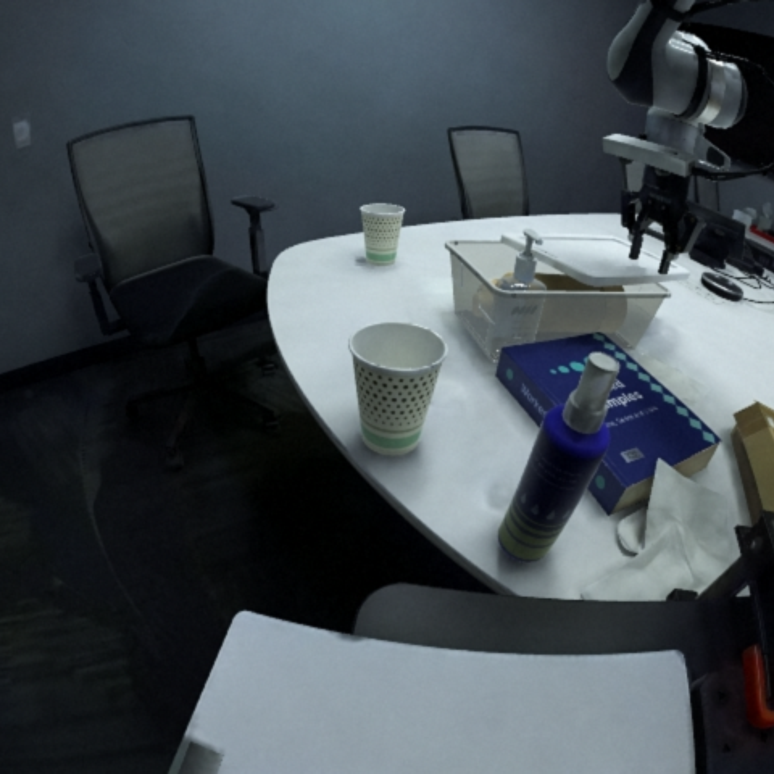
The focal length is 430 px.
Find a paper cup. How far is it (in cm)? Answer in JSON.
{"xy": [394, 371], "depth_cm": 35.4}
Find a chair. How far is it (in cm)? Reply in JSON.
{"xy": [497, 174], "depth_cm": 162.0}
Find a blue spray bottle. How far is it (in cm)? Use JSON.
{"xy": [539, 486], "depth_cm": 27.6}
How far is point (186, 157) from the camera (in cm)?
137.4
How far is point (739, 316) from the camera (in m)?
0.736
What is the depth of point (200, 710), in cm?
11.8
